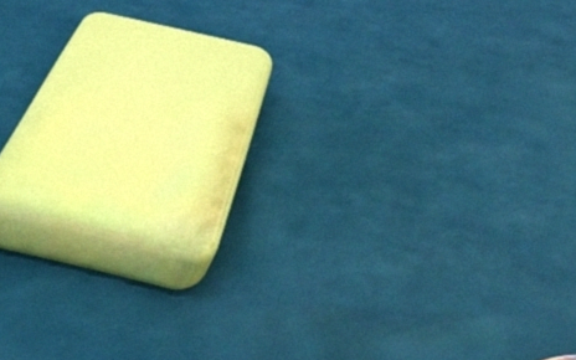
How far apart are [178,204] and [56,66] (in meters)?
0.074

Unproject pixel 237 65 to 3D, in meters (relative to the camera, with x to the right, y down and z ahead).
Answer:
(-0.018, -0.041, 0.262)

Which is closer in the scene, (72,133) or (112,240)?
(112,240)

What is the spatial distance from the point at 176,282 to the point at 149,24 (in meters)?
0.106

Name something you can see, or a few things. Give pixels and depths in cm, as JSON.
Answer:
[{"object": "yellow sponge", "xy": [127, 88], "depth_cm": 24.9}]

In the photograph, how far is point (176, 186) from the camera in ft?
0.737

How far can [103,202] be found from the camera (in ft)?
0.711

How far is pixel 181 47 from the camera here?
265 millimetres

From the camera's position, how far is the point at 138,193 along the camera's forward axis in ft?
0.727

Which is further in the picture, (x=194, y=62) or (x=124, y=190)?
(x=194, y=62)

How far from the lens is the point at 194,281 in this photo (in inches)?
8.65

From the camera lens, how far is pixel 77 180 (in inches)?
8.74

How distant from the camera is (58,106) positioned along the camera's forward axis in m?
0.240

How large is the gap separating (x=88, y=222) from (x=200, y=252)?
3.4cm

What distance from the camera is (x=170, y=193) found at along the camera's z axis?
0.222 meters

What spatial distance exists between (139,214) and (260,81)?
7.2 centimetres

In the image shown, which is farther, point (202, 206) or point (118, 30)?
point (118, 30)

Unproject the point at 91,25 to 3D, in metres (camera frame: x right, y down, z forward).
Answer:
(-0.072, -0.057, 0.268)
